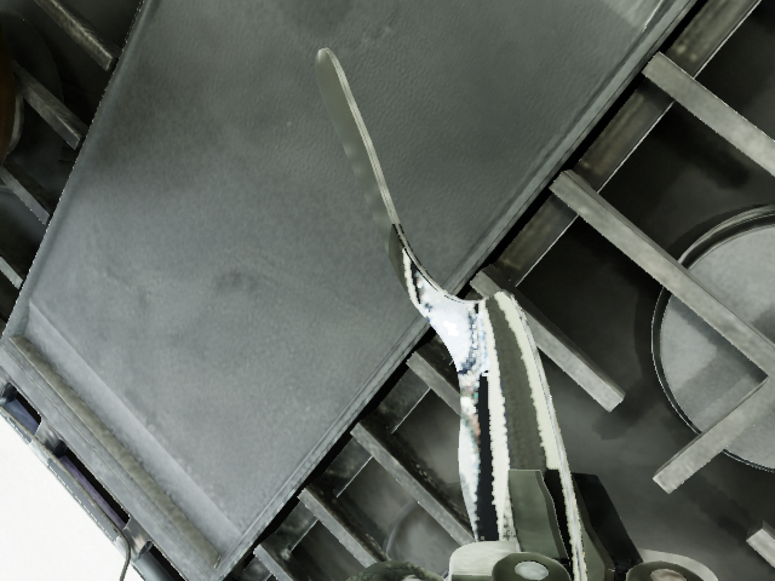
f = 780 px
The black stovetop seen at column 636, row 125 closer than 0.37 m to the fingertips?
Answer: yep
